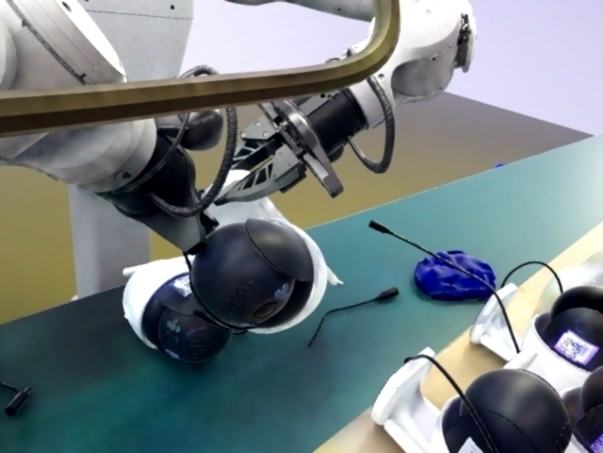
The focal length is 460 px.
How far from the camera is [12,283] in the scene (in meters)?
1.79

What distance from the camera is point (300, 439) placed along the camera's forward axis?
0.51 metres

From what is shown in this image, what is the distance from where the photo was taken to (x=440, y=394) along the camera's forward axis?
587mm

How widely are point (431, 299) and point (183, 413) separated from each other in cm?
45.5

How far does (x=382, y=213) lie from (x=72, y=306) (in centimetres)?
68.0

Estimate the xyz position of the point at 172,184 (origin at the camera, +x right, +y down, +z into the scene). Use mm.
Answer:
(-102, -33, 364)

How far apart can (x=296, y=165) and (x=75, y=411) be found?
0.35 m

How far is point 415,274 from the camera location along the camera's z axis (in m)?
0.81

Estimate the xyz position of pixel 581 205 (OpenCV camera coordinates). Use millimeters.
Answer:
(814, -62, 1335)

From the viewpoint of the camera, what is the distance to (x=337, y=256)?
0.87m

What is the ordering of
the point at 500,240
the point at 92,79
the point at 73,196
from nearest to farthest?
the point at 92,79, the point at 73,196, the point at 500,240

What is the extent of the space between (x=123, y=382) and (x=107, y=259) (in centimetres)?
25.6

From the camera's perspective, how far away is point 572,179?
5.082ft

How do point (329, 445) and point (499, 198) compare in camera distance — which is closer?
point (329, 445)

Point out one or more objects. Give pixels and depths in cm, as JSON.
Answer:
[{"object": "black cable", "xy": [382, 295], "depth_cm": 75.3}, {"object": "long brown bar", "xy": [174, 92], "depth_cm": 9.5}]

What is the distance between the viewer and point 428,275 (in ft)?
2.65

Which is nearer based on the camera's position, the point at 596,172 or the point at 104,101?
the point at 104,101

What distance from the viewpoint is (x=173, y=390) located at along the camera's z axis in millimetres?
539
